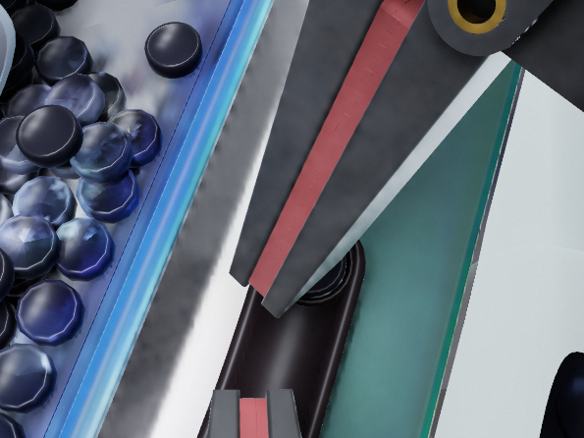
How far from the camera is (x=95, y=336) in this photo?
0.160 m

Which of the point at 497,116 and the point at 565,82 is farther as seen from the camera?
the point at 497,116

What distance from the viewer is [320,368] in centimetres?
15.2

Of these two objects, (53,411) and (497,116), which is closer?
(53,411)

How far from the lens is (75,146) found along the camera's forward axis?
0.547ft

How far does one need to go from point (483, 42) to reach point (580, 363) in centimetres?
22.0

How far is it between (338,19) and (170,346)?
100 mm

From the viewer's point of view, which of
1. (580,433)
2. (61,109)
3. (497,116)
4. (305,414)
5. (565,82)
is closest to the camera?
(565,82)

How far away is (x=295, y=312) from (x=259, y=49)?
0.084 meters

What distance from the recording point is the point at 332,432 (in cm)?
15.4

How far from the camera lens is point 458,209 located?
17.8cm

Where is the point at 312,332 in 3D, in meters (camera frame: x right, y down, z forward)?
(0.005, 0.027, 0.157)

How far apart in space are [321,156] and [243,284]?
0.139ft

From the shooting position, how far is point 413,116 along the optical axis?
3.41 inches

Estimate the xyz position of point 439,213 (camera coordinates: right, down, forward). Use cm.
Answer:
(3.8, -0.1, 17.8)

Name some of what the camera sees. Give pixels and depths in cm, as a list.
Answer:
- small round dark button [185, 50]: 19.0 cm

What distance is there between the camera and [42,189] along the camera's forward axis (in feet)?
0.565

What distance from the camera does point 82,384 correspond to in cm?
12.1
